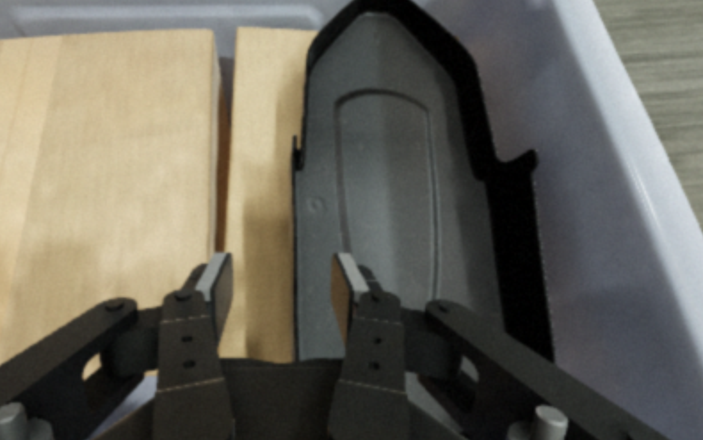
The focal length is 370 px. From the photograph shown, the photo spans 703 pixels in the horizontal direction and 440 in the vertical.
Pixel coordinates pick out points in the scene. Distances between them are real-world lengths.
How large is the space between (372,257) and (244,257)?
0.279ft

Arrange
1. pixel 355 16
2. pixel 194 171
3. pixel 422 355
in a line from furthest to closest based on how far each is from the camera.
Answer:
1. pixel 355 16
2. pixel 194 171
3. pixel 422 355

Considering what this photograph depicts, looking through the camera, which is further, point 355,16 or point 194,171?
point 355,16

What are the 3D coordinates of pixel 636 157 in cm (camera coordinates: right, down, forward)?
(13.7, -3.1, 21.8)

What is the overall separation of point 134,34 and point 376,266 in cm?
26.1

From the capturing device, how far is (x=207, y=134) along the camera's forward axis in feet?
0.81

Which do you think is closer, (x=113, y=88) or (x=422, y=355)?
(x=422, y=355)

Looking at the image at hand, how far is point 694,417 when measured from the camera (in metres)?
0.19

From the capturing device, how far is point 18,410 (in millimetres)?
57

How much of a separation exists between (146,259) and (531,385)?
0.21 m

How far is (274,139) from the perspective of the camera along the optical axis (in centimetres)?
26.6

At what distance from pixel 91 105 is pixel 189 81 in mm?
74

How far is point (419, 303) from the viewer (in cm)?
24.6

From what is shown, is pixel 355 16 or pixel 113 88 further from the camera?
pixel 355 16

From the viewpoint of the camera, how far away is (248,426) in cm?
6.4

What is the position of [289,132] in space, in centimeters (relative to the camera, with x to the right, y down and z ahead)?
(-5.2, -6.5, 27.1)

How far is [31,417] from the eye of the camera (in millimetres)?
63

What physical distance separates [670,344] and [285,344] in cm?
18.4

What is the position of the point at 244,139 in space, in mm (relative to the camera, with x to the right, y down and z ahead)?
(-83, -59, 260)

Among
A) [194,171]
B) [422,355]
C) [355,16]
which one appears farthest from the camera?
[355,16]

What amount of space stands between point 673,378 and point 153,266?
0.27 m

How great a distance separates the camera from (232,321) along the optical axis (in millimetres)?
220

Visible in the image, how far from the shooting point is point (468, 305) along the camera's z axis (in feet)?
0.82
